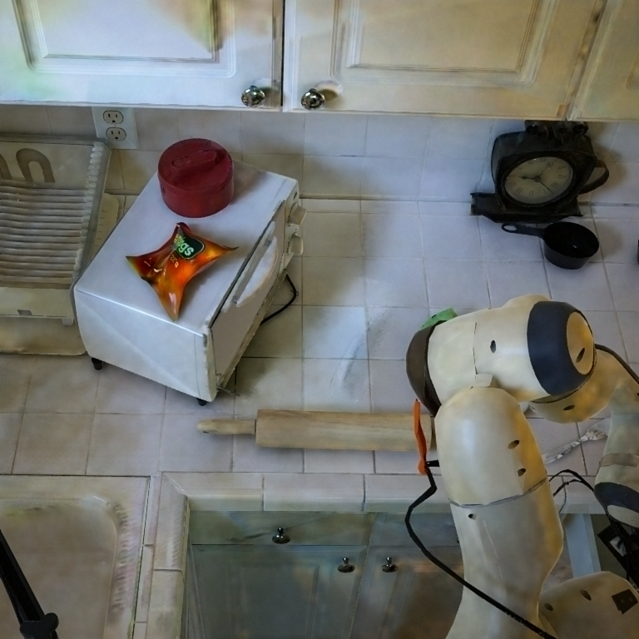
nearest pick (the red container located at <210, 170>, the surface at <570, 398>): The surface at <570, 398>
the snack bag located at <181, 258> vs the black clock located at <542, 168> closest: The snack bag
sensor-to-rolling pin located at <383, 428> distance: 5 ft
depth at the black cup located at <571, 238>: 6 ft
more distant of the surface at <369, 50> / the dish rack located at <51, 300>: The dish rack located at <51, 300>
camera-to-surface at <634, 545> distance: 5 ft
